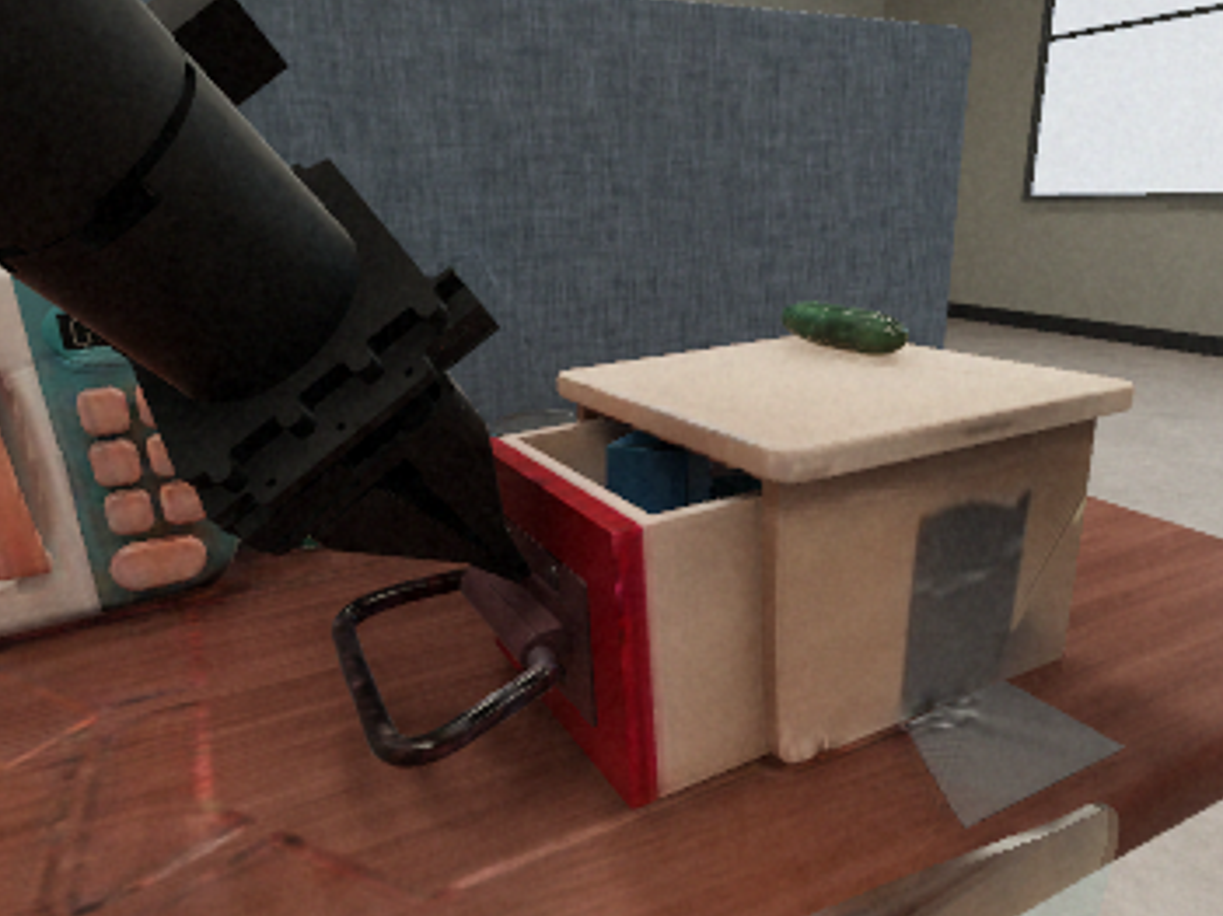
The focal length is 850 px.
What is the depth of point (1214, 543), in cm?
42.1
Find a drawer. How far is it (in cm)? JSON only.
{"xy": [634, 582], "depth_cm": 22.6}
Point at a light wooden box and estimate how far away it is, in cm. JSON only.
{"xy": [903, 554], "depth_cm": 26.2}
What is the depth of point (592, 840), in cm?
23.9
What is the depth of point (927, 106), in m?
0.661
